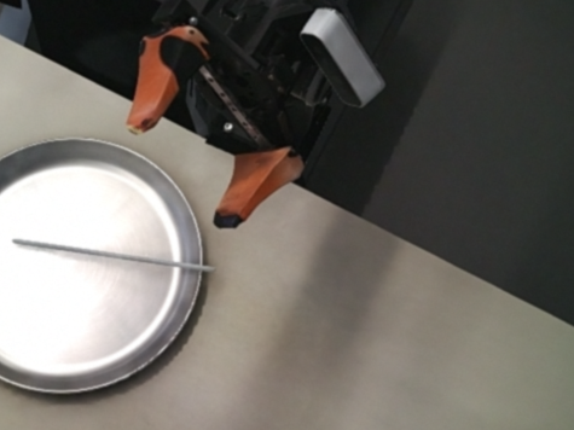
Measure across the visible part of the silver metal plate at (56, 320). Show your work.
Actual size ≈ 25.9 cm
Edges: (67, 137), (67, 393)
Size in the image = 393 − 137 = 256 px
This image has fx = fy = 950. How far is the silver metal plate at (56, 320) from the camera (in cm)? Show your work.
Distance = focal length × actual size ÷ size in the image = 950 × 25.9 ÷ 256 = 96.1 cm
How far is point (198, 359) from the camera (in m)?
0.893
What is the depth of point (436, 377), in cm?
88.2
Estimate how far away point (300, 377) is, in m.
0.885
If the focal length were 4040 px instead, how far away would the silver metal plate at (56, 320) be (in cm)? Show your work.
Distance = focal length × actual size ÷ size in the image = 4040 × 25.9 ÷ 256 = 408.7 cm
